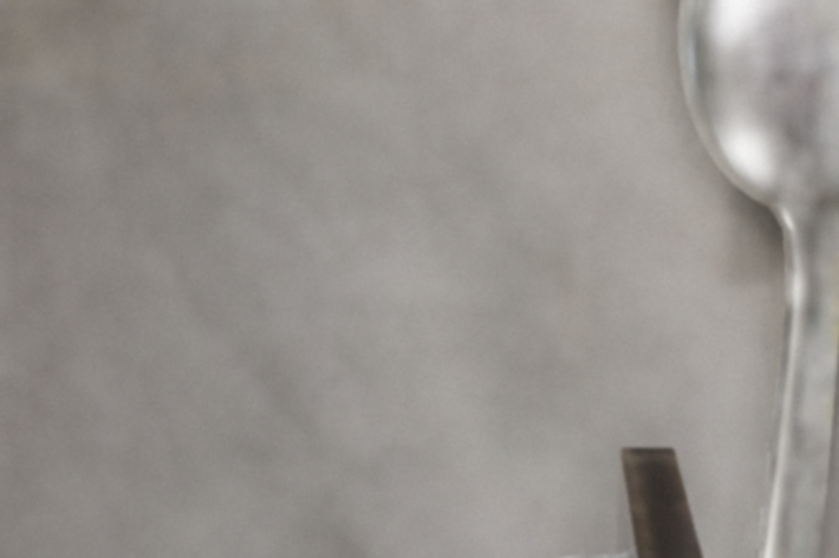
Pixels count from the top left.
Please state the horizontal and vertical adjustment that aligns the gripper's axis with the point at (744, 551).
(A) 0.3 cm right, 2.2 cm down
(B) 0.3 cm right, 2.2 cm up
(A) 0.3 cm right, 2.2 cm down
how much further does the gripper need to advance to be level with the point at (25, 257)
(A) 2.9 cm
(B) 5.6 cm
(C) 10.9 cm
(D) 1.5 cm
(A) 2.9 cm
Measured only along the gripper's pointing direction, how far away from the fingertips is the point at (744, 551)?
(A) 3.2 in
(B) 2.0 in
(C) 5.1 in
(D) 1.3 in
(D) 1.3 in
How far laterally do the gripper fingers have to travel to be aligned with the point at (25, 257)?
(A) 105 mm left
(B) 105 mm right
(A) 105 mm left
